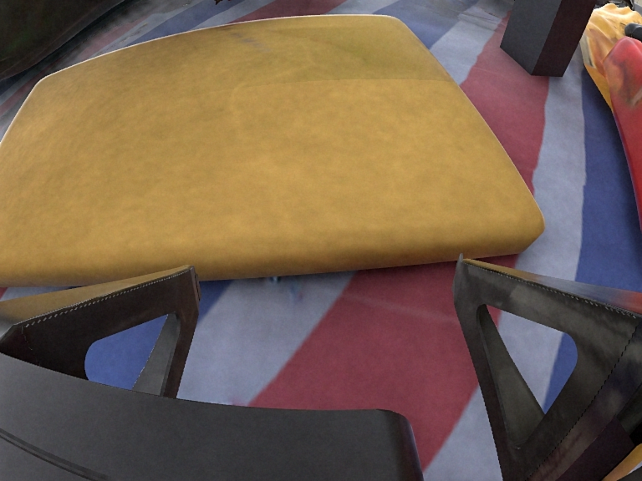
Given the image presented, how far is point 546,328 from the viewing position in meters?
0.13

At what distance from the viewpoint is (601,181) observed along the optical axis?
17.4 centimetres

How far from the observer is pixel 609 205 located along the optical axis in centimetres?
16.4

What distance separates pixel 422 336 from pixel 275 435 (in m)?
0.12

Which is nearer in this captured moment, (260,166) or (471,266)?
(471,266)

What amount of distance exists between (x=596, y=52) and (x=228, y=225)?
0.42 metres

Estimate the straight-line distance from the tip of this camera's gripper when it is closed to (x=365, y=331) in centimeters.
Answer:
4.2

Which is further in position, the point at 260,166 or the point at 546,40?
the point at 546,40

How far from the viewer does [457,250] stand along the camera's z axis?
13.3 centimetres

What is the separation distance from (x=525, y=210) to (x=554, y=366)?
0.07m

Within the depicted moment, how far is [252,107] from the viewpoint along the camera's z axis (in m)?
0.16

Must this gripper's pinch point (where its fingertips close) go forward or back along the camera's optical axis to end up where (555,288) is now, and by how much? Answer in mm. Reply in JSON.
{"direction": "back", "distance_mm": 49}

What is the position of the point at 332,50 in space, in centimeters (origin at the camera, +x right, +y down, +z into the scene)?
(0.7, -12.6, 19.4)

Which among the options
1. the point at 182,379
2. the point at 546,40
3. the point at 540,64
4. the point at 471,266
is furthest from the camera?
the point at 540,64

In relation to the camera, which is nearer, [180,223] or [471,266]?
[471,266]

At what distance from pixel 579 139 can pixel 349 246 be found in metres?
0.22

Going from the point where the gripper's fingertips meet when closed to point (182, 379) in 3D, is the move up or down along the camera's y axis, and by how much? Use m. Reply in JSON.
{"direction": "down", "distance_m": 0.046}

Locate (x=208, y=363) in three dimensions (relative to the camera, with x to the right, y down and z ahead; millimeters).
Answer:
(-47, 52, 126)

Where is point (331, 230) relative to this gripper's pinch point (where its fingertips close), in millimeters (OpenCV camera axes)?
(2, -16, 22)

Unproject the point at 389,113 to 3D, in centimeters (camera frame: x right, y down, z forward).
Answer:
(3.5, -6.6, 16.0)

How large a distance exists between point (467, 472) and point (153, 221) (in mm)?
168

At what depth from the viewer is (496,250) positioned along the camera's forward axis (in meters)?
0.14

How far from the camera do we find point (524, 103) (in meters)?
0.21

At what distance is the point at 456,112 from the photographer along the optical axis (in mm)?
162

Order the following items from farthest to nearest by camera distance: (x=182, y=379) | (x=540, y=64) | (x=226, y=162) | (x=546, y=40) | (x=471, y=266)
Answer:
1. (x=540, y=64)
2. (x=546, y=40)
3. (x=226, y=162)
4. (x=182, y=379)
5. (x=471, y=266)

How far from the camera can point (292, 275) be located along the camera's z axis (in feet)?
0.48

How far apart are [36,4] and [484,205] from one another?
0.43 metres
